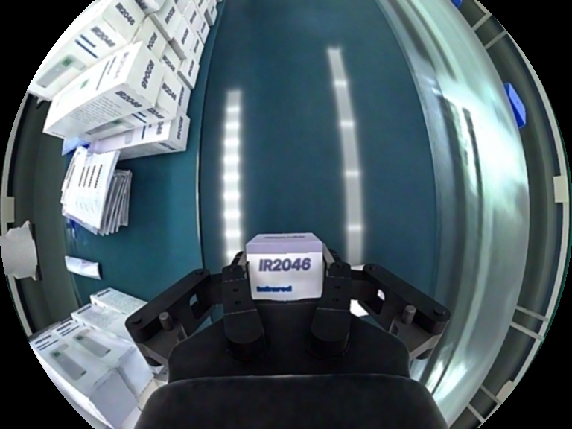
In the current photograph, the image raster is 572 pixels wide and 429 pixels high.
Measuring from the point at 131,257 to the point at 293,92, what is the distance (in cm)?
33.8

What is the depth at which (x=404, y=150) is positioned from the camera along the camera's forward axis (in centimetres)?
24.0

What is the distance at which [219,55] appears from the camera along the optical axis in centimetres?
23.6

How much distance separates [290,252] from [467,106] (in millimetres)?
439

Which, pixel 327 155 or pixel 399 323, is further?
pixel 327 155

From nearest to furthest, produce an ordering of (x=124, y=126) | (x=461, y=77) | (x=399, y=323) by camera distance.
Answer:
(x=399, y=323)
(x=124, y=126)
(x=461, y=77)

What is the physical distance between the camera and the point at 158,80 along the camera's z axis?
128 millimetres

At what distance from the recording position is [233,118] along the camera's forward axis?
238mm

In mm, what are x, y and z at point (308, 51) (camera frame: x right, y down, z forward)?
(36, -256, 237)

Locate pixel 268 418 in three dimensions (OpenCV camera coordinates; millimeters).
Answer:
(-2, 25, 15)

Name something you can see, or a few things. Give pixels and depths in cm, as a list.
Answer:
- carton [112, 100]: 10.2 cm

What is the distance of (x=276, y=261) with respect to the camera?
120 mm

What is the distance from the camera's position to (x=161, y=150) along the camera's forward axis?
8.57 inches

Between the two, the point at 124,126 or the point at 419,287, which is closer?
the point at 124,126

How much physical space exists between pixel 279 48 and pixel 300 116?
0.136 meters

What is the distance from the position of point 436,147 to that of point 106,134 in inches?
18.69

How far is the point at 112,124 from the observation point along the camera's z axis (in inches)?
6.13

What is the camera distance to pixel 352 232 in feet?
0.793
